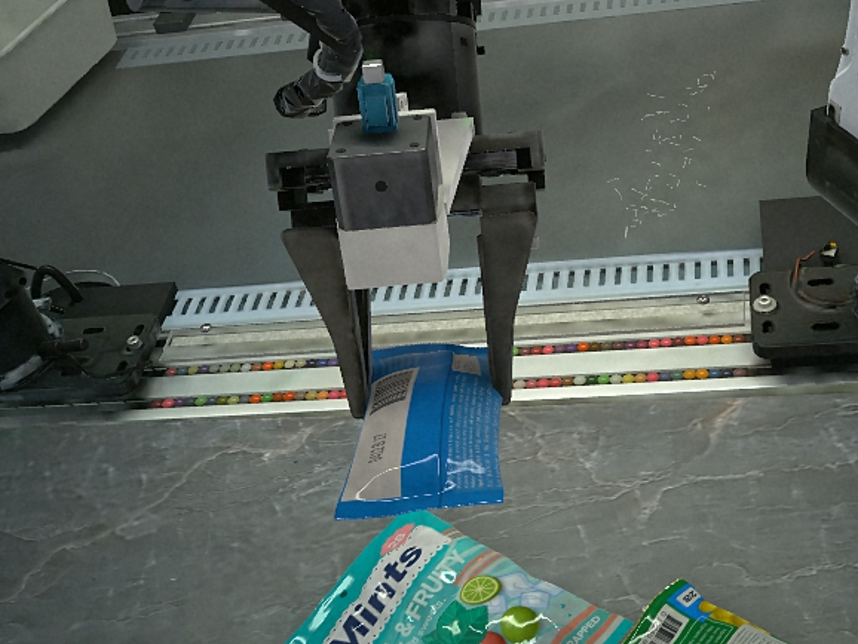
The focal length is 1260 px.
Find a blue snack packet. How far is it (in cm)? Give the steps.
Position in the image: (440, 398)
Edge pixels: (360, 432), (498, 428)
Size in pixels = √((498 - 360)² + (432 - 428)²) = 138 px
True size ≈ 5.0 cm
Distance = focal length · true size / size in pixels = 1260 · 5.0 / 138 = 45.7 cm
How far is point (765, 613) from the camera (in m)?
0.650
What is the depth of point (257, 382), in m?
0.849
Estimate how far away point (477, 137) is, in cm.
45.7
